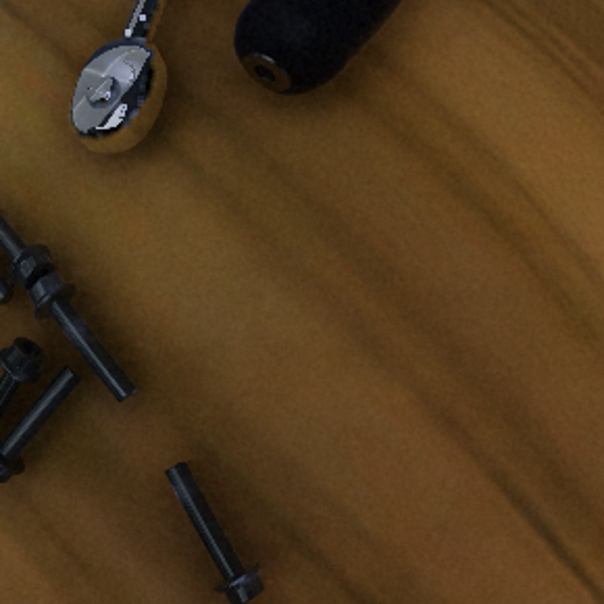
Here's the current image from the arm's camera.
I'd like the distance from the camera to the red handled ratchet wrench at (x=101, y=111).
[A] 22.1 centimeters [B] 15.4 centimeters [C] 10.7 centimeters
[C] 10.7 centimeters
What depth does the camera see the black handled bit driver at (x=300, y=36) at?
[A] 9.8 centimeters [B] 6.1 centimeters
[A] 9.8 centimeters
What's the distance from my viewpoint to point (x=269, y=42)?
[A] 10.0 centimeters [B] 15.0 centimeters
[A] 10.0 centimeters
Tell me how far it is between the black handled bit driver at (x=300, y=36) and the red handled ratchet wrench at (x=101, y=111).
[A] 7.9 centimeters [B] 5.0 centimeters
[B] 5.0 centimeters
I want to know how far point (x=21, y=428) is from the camera.
[A] 17.6 centimeters [B] 6.4 centimeters [C] 10.6 centimeters [D] 29.2 centimeters
[C] 10.6 centimeters
